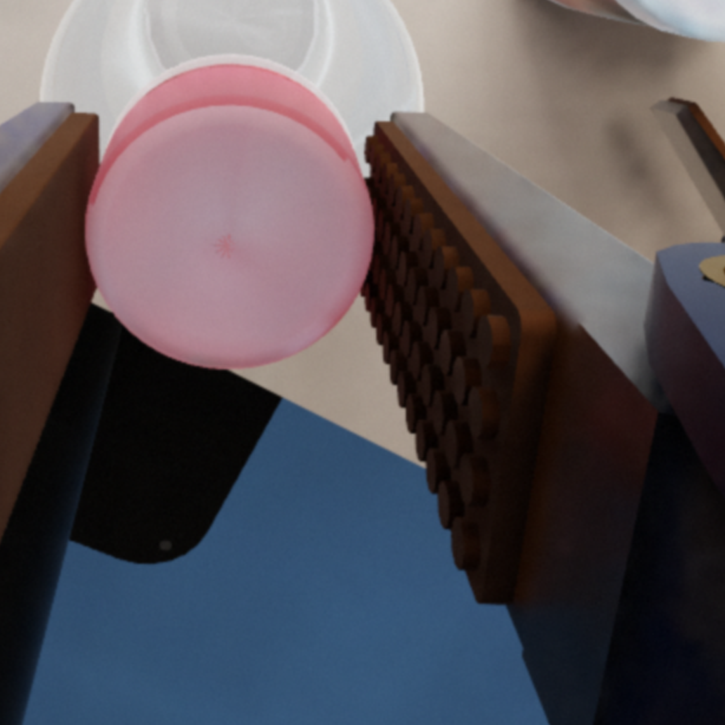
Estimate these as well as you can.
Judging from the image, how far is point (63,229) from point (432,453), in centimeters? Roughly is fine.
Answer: It's about 4 cm.
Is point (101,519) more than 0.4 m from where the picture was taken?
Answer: yes
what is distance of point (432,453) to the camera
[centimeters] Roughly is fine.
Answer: Estimated at 7 cm.
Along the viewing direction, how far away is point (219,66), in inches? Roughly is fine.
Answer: Close to 4 in.
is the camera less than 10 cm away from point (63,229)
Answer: yes
